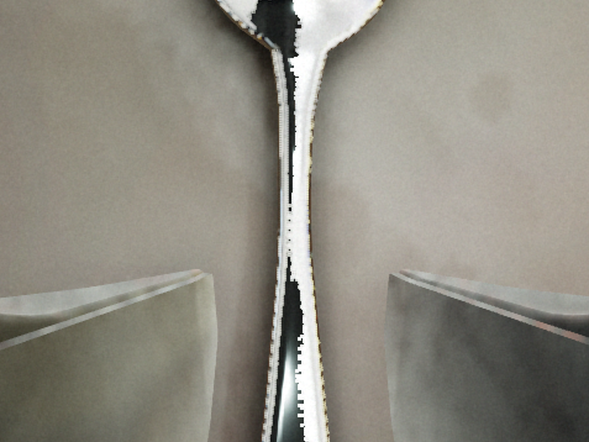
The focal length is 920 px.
Q: how about the spot at (406, 199), is it farther than 8 centimeters from the camera
A: yes
Q: Who's closer to the camera, the spot at (168, 332) or the spot at (364, 110)?
A: spot at (168, 332)
Q: What distance separates the spot at (278, 295) from the camera, in centimeters? Number only.
A: 14.6
Q: farther from camera: the spot at (31, 94) or the spot at (411, 338)?
A: spot at (31, 94)
